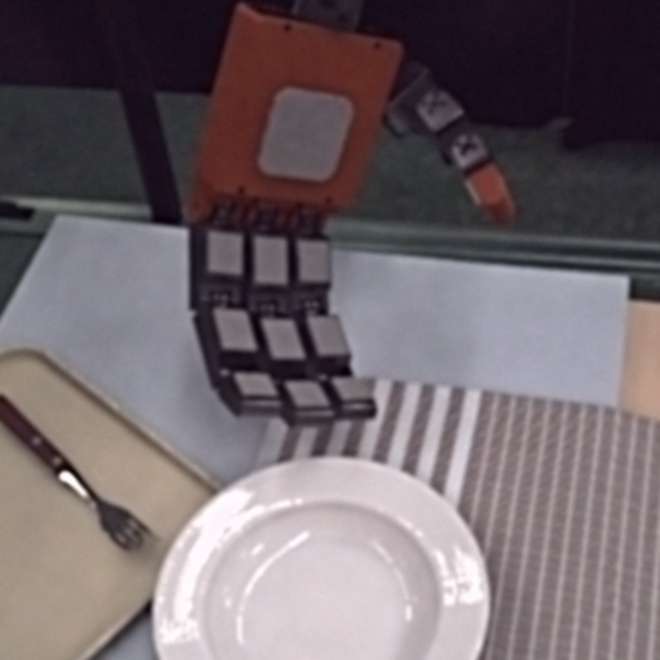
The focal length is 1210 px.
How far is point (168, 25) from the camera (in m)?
2.17
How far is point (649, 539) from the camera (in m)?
0.82
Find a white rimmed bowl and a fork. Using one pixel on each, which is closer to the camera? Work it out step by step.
White rimmed bowl: pixel (417, 630), depth ≈ 76.9 cm
Fork: pixel (5, 408), depth ≈ 92.8 cm
Compare the depths: 76.9 < 92.8
Closer to the camera: white rimmed bowl
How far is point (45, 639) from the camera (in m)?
0.81
